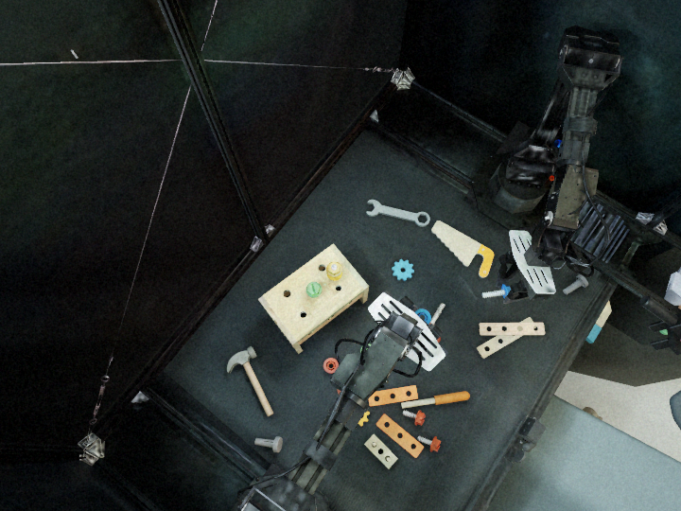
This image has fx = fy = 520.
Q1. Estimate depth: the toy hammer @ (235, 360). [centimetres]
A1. 118.2 cm

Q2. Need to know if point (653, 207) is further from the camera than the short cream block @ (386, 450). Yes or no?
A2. Yes

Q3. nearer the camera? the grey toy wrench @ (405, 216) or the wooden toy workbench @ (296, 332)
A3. The wooden toy workbench

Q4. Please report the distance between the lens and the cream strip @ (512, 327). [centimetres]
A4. 121.3 cm

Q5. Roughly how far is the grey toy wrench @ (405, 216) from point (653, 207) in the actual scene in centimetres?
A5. 61.7 cm

